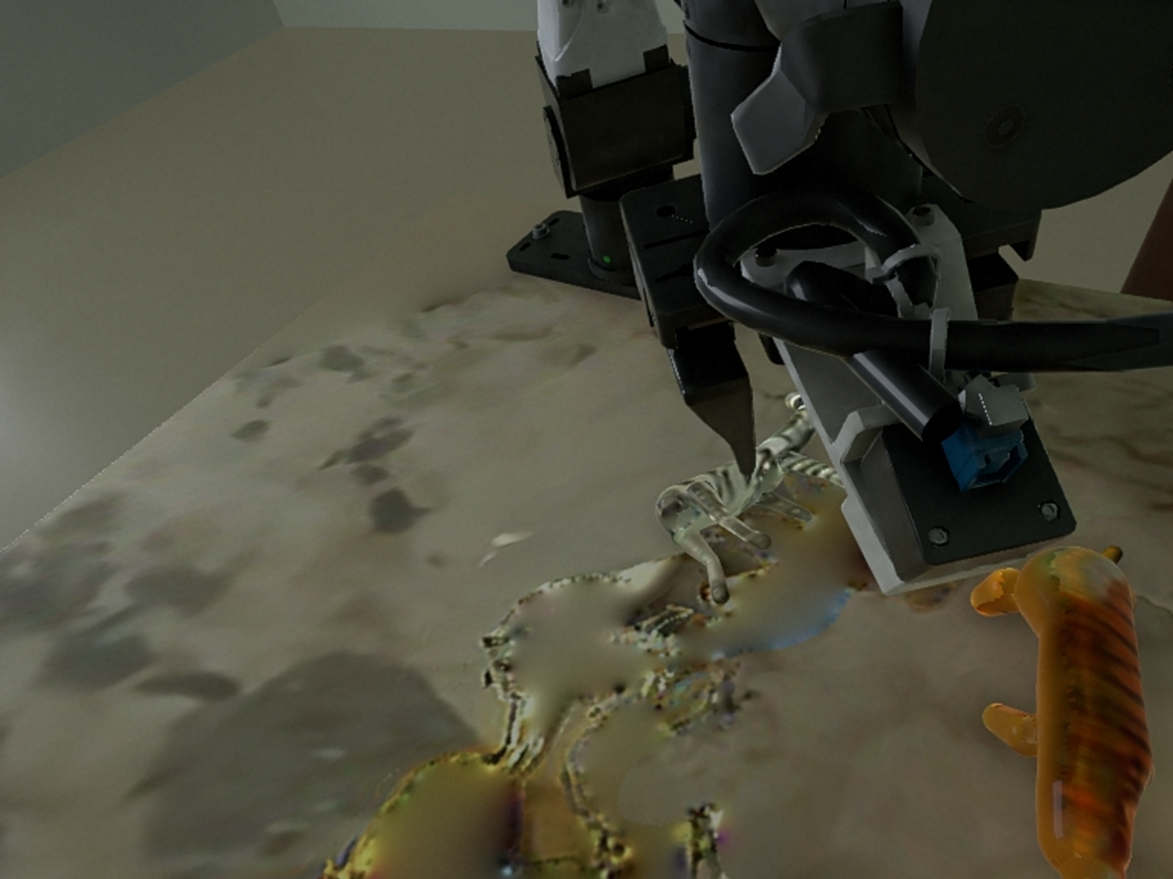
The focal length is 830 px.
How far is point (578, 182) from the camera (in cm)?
47.3
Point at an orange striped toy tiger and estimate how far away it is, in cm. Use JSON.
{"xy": [1086, 611], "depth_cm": 27.7}
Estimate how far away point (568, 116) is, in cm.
44.0
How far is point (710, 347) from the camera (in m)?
0.244
